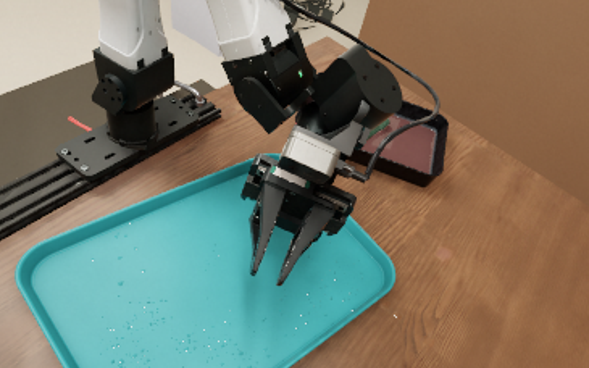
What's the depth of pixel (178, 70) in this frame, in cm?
207.4 cm
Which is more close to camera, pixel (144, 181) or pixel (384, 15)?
pixel (144, 181)
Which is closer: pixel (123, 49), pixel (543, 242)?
pixel (123, 49)
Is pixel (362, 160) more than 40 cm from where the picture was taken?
yes
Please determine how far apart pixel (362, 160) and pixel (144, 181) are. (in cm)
34.7 cm
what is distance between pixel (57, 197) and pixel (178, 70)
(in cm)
156.7 cm
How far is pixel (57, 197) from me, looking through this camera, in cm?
60.4 cm
